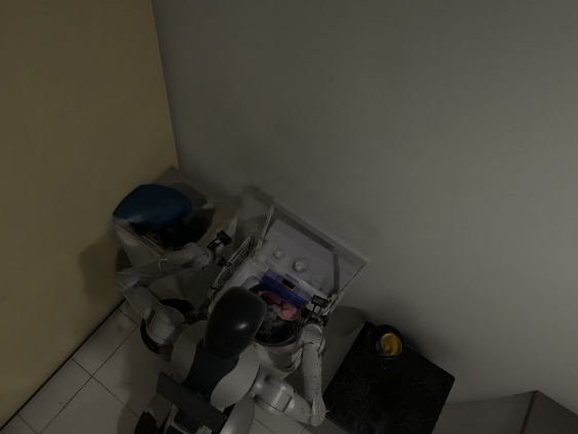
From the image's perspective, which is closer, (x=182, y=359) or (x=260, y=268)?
(x=182, y=359)

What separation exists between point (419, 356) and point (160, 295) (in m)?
1.801

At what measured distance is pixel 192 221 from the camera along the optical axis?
2074 millimetres

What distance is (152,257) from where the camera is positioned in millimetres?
1888

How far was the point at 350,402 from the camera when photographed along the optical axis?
1.640 metres

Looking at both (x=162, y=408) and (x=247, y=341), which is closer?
(x=247, y=341)

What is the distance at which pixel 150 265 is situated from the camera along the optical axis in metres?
1.351

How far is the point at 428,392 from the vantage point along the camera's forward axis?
5.728 feet

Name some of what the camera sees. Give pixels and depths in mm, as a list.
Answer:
- black gas stove [361,426]: 1574 mm

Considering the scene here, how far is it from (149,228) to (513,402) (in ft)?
7.129

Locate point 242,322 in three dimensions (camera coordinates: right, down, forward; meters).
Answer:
(-0.136, 0.308, 0.926)

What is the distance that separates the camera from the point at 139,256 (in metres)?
2.022

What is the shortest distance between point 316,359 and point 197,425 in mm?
637

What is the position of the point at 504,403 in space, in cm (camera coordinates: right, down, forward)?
(115.3, 104.9, 193.7)

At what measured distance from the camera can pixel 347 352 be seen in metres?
1.791

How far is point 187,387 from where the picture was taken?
3.601 feet

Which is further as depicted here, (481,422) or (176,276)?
(481,422)

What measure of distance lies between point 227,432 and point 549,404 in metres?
1.632
